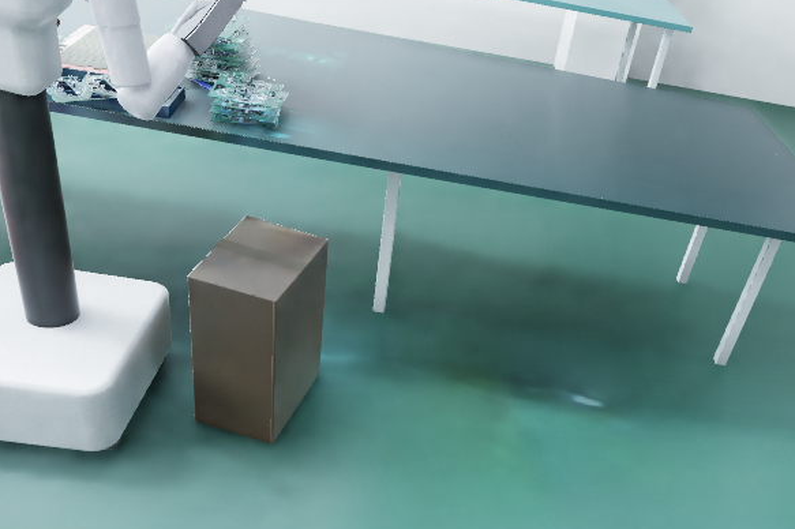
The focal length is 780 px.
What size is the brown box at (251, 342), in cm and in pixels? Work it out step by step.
Actual span ≈ 61.1 cm
Endpoints: (245, 436), (260, 219)
Span in pixels = √((260 − 245)² + (436 − 219)²) = 218 px
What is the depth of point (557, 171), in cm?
226.6
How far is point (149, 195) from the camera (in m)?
3.161
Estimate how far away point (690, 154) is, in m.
2.591
